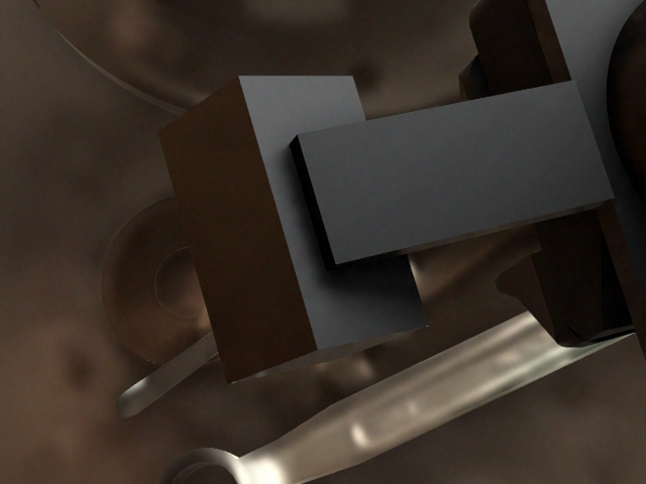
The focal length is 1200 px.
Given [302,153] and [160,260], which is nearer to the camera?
[302,153]

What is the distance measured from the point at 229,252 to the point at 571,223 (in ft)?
0.24

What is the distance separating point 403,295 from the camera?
0.18 m

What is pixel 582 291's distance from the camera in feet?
0.73

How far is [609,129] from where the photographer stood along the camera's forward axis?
20.8 cm

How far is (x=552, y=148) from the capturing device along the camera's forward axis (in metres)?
0.19

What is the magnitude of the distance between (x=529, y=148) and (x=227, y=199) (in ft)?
0.15

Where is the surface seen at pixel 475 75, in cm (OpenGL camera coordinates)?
(3.0, 3.3, -23.6)

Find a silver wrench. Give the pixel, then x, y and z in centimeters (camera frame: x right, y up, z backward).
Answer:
[349,429], at (0.7, -4.8, -30.6)

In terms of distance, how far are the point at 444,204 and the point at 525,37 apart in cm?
5.7

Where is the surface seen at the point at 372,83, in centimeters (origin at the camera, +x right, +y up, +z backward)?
(1.3, 4.2, -31.8)

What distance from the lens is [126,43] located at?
0.33 metres

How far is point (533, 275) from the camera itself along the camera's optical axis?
0.781ft

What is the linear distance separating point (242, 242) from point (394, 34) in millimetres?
154

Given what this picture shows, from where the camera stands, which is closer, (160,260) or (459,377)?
(459,377)

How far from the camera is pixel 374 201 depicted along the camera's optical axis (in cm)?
17.5

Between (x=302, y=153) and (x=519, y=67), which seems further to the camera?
(x=519, y=67)

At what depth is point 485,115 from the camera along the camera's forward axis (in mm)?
184
